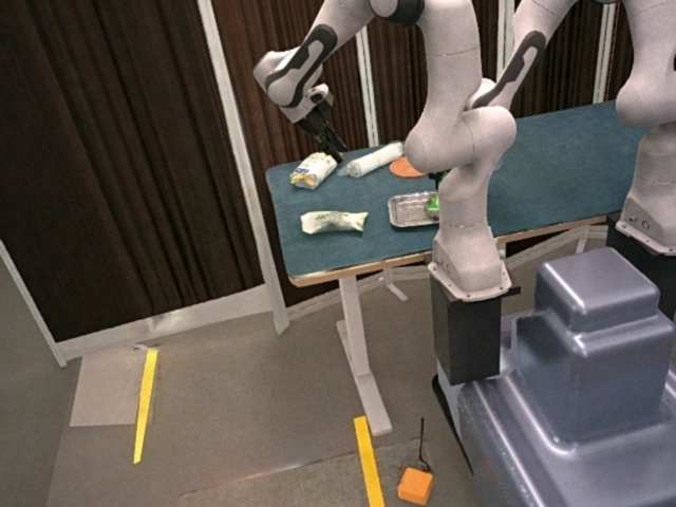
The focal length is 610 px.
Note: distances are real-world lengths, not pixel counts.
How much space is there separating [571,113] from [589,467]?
130.4 cm

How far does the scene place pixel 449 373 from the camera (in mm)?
1640

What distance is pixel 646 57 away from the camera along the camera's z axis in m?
1.350

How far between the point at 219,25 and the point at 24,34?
22.81 inches

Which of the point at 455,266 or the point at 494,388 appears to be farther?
the point at 494,388

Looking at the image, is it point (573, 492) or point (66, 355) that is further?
point (66, 355)

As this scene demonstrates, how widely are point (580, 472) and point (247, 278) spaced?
4.561 feet

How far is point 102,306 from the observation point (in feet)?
7.905

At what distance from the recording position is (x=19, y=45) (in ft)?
6.091

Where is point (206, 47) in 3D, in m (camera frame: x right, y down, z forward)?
(-0.410, -0.644, 1.905)

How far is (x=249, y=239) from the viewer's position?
2287mm

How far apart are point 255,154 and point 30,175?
0.768 meters

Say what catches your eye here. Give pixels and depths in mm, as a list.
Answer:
- white snack bag (322, 219): 1734 mm
- white straws (376, 160): 2029 mm
- orange block (423, 482): 1825 mm
- metal tray (405, 204): 1830 mm

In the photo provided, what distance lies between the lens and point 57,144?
2034 millimetres

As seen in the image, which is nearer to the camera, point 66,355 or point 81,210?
point 81,210

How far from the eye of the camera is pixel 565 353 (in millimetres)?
1362

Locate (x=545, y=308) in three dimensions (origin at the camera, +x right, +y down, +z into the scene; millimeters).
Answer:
(497, 133, 1461)

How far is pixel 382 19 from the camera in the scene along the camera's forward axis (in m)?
1.217
